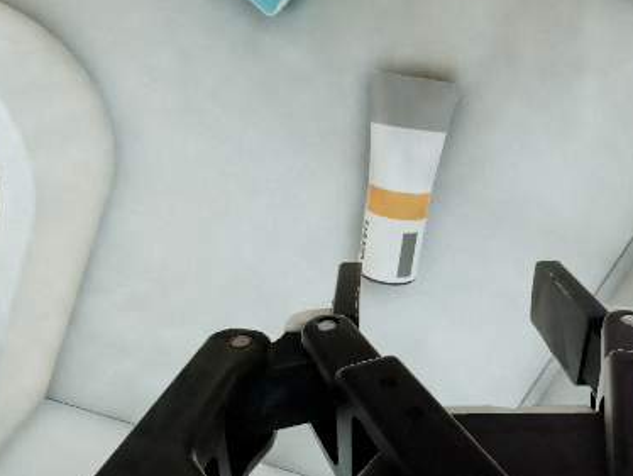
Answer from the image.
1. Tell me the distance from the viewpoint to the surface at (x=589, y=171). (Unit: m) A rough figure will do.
approx. 0.25 m
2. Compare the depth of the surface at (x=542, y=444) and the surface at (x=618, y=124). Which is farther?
the surface at (x=618, y=124)
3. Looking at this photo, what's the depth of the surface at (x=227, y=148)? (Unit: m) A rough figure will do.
approx. 0.26 m
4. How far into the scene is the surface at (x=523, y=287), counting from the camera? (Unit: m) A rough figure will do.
approx. 0.27 m
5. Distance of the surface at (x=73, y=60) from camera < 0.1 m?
no
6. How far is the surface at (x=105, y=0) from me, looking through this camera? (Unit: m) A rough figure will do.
approx. 0.24 m
